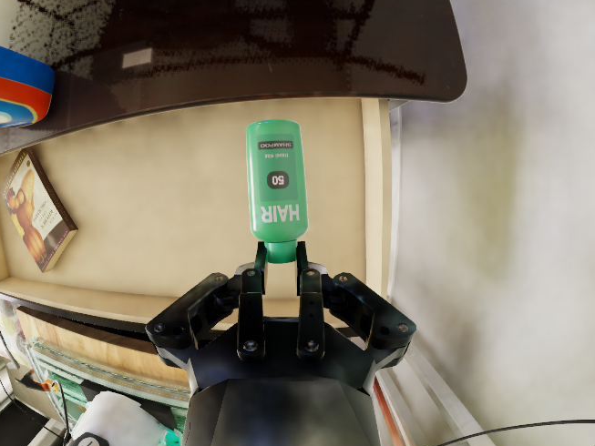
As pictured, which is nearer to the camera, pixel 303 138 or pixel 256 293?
pixel 256 293

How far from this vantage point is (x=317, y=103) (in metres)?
0.32

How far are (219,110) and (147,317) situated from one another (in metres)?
0.29

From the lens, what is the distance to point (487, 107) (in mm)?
430

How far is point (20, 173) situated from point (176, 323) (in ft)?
1.61

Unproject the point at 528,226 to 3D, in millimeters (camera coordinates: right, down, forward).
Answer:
(402, 11, 351)

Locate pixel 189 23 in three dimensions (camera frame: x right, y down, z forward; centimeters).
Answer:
(-9.9, -18.6, 18.9)

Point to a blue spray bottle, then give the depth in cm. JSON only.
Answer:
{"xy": [16, 101], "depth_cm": 13.8}

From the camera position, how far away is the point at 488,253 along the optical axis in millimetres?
466

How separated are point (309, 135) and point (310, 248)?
0.484 feet

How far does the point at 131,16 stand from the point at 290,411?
1.094 feet

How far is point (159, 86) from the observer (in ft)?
0.66

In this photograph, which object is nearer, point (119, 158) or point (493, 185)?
point (119, 158)

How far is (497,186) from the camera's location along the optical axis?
1.432 ft

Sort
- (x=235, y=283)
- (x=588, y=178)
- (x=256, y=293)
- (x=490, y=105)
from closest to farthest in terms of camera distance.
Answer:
(x=256, y=293), (x=235, y=283), (x=588, y=178), (x=490, y=105)

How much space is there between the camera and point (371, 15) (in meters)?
0.19

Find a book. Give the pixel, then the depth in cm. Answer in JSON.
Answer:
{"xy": [46, 228], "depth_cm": 31.7}

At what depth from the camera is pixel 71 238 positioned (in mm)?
345

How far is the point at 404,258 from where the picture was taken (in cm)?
92.3
